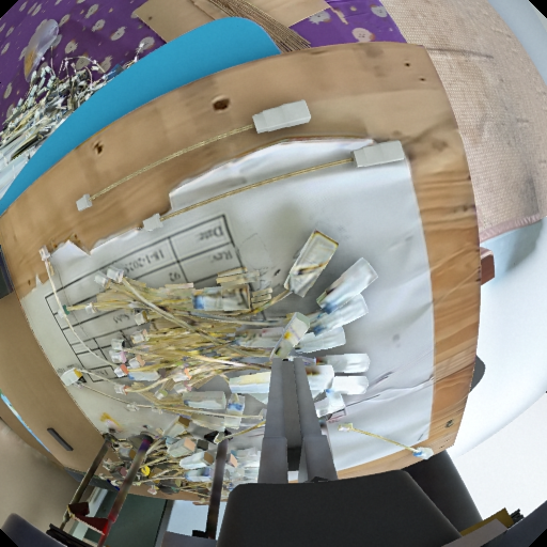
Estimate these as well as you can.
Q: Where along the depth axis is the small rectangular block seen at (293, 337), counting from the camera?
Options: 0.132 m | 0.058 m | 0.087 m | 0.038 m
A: 0.132 m
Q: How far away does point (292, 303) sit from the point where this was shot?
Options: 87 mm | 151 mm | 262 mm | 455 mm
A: 151 mm
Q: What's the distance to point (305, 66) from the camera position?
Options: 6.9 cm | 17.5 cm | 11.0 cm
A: 11.0 cm
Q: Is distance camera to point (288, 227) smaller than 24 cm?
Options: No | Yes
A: Yes
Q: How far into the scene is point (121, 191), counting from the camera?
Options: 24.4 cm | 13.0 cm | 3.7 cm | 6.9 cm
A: 13.0 cm
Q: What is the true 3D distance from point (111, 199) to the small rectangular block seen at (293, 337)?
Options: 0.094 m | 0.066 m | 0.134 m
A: 0.134 m
